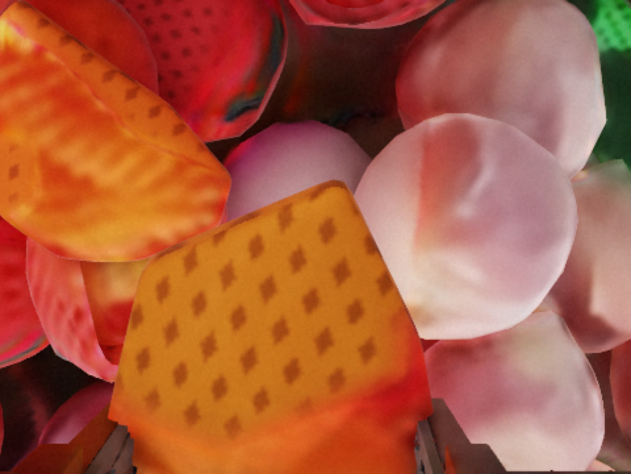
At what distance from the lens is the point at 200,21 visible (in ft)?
0.990

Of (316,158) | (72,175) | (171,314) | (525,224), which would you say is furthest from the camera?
(316,158)

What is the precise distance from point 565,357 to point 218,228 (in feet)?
0.662

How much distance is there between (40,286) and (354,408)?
170mm

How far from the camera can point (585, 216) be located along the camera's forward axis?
0.368 meters

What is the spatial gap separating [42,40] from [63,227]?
5.5cm

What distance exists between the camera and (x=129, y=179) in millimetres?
265

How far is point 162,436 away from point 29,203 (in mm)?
122

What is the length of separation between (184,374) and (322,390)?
0.083ft

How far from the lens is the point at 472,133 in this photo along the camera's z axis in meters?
0.302

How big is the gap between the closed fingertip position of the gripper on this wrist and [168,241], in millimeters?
106

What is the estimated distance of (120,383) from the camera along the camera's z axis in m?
0.174

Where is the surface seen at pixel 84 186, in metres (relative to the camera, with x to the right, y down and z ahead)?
(-0.067, -0.015, 0.266)

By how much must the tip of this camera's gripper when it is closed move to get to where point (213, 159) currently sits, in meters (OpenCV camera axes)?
(-0.024, -0.065, 0.092)

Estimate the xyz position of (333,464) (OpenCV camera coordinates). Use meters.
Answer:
(0.003, 0.044, 0.176)

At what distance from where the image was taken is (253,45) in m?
0.311

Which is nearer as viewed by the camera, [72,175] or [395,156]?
[72,175]

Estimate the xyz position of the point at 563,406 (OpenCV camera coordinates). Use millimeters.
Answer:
(88, 60, 322)

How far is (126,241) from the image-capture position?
10.89 inches

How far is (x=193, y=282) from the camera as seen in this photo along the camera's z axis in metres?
0.164

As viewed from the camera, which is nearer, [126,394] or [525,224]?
[126,394]

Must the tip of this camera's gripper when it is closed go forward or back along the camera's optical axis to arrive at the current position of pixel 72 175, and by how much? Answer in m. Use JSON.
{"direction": "forward", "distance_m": 0.075}

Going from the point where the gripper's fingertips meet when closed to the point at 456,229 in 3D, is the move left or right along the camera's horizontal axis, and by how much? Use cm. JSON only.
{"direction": "right", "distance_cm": 5.3}

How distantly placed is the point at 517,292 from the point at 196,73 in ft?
0.423

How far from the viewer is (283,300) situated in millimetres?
161

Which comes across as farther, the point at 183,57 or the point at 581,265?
the point at 581,265

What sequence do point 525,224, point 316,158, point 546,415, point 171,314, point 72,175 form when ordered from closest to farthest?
point 171,314 → point 72,175 → point 525,224 → point 546,415 → point 316,158
